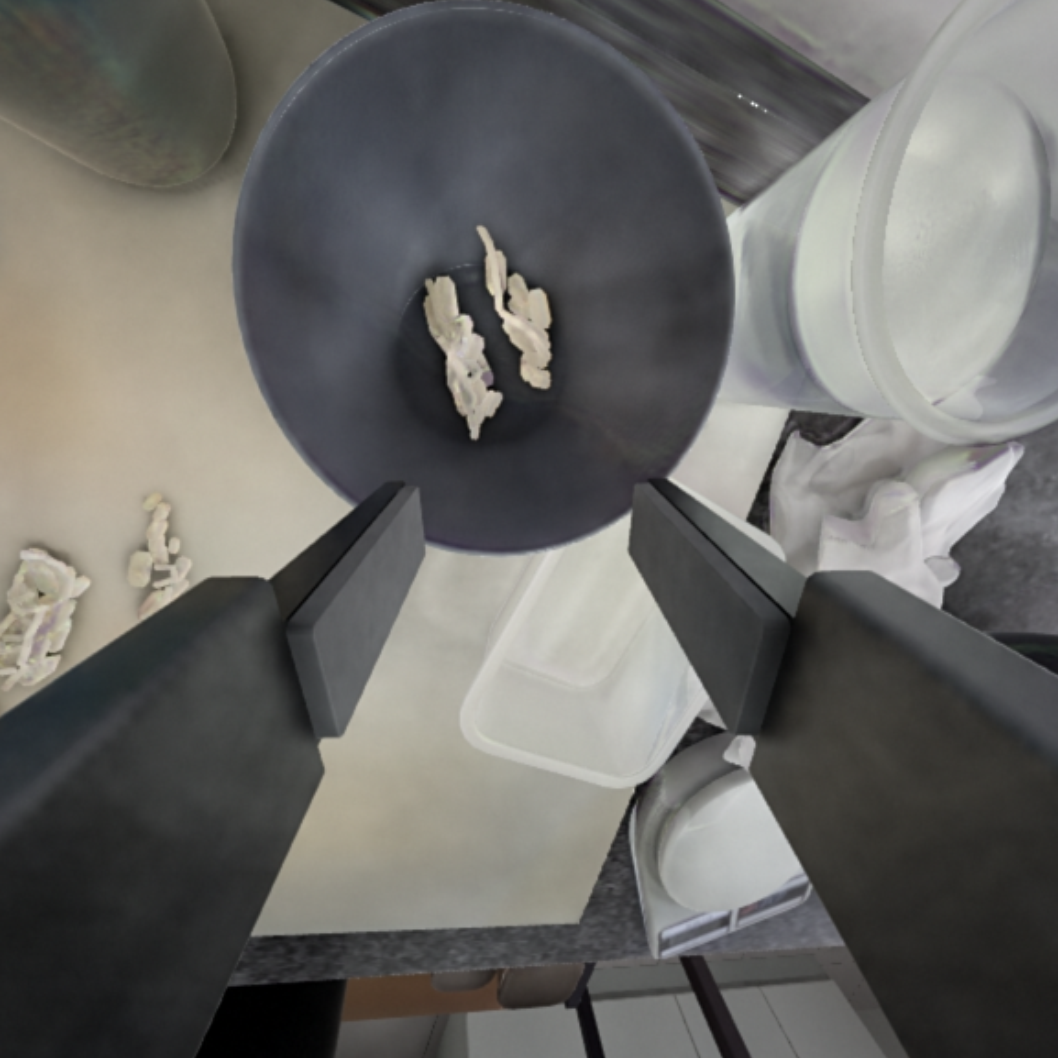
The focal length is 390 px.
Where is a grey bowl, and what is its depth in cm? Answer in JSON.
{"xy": [486, 151], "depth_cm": 13.3}
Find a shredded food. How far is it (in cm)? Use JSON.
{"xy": [451, 321], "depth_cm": 17.3}
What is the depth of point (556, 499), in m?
0.159
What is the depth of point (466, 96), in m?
0.114
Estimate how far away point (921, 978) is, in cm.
2.8
